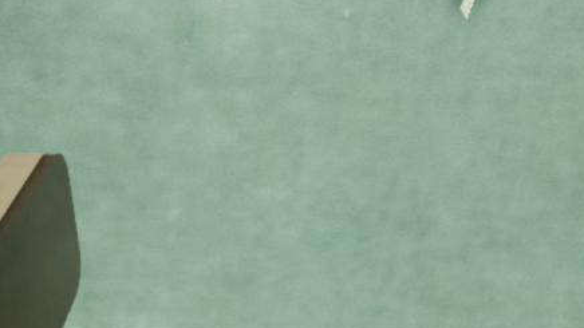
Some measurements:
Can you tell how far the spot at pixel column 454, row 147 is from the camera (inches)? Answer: ~17.5 inches.
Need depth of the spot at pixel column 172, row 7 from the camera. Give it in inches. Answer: ~16.1 inches.
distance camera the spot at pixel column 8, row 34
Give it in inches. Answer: ~16.4 inches.
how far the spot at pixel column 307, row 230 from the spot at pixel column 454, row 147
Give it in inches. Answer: ~3.9 inches.
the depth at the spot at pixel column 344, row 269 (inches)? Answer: ~19.0 inches.
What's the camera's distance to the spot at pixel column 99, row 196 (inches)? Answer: ~18.1 inches.
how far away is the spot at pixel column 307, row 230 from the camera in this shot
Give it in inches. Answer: ~18.5 inches.
